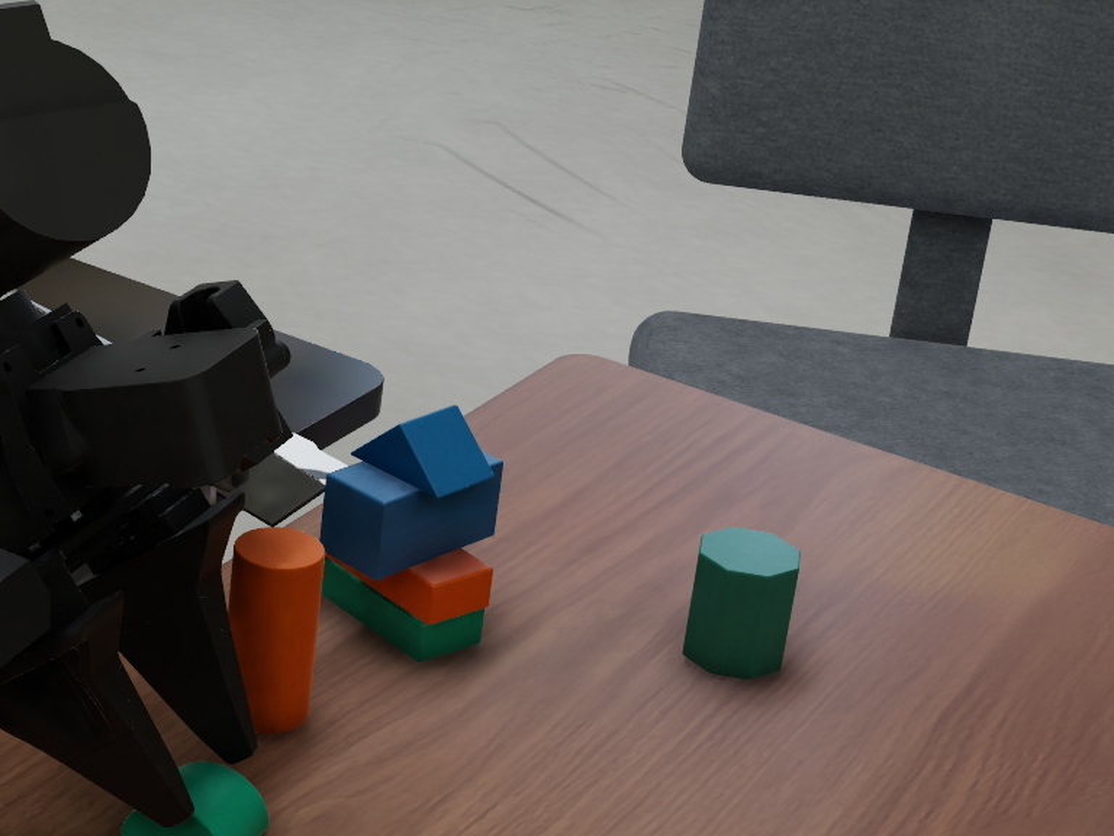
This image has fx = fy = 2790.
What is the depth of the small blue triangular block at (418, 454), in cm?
94.2
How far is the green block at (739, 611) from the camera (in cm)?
98.0
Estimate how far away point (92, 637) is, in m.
0.772
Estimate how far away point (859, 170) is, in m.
2.077
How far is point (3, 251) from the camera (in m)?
0.730
